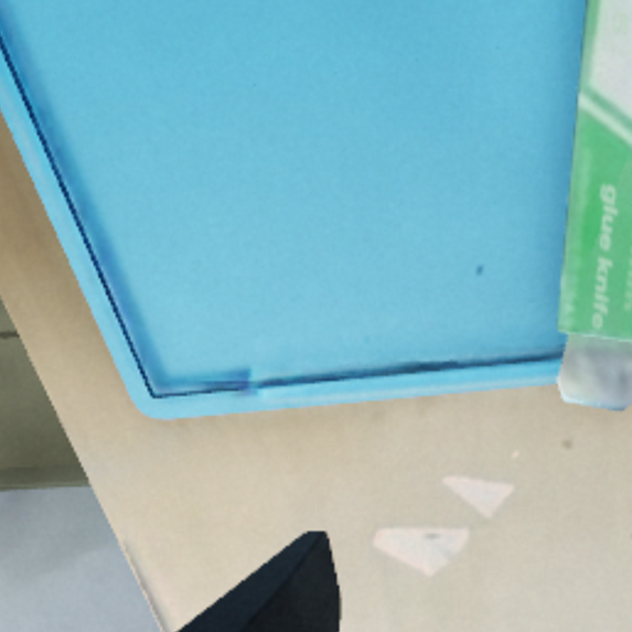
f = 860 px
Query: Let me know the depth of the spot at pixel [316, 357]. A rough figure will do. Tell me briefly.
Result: Approximately 21 centimetres.
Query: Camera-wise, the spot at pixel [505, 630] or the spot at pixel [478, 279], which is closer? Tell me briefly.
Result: That's the spot at pixel [478, 279].
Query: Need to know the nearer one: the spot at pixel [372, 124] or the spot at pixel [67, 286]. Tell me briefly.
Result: Going with the spot at pixel [372, 124].
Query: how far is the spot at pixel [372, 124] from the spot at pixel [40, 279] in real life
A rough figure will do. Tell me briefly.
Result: Best guess: 9 centimetres.
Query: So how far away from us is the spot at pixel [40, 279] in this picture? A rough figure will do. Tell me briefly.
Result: 22 centimetres from the camera.
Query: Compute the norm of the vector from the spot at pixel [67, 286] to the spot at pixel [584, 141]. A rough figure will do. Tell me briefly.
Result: It's about 12 centimetres.
